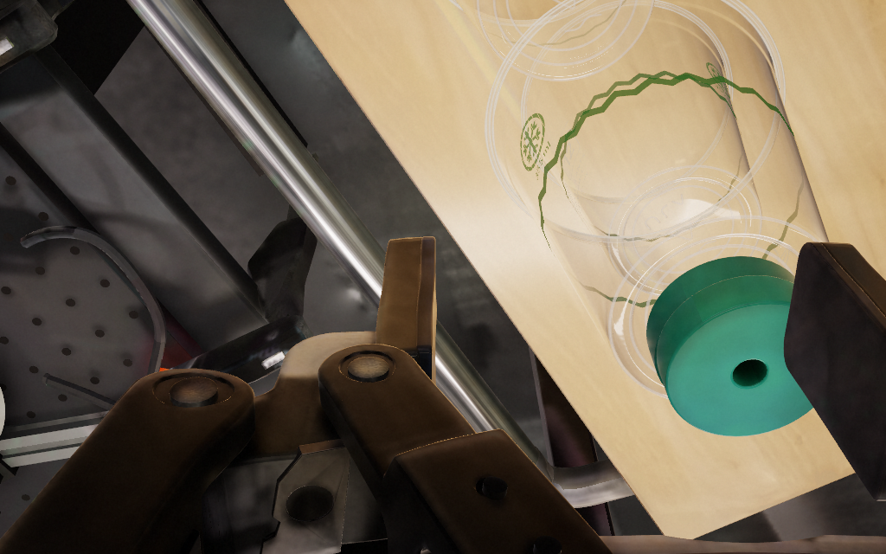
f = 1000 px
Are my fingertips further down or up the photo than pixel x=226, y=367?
up
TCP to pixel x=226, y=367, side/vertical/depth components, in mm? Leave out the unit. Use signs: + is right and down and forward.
(-144, +223, +352)
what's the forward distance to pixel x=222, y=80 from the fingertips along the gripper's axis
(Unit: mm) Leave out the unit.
300
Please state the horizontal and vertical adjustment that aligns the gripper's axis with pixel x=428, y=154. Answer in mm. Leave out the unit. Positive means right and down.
(-28, +72)
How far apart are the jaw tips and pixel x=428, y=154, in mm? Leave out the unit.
293
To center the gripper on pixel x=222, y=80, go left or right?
left
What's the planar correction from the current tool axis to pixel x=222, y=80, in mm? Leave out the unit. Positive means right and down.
(-120, +43)
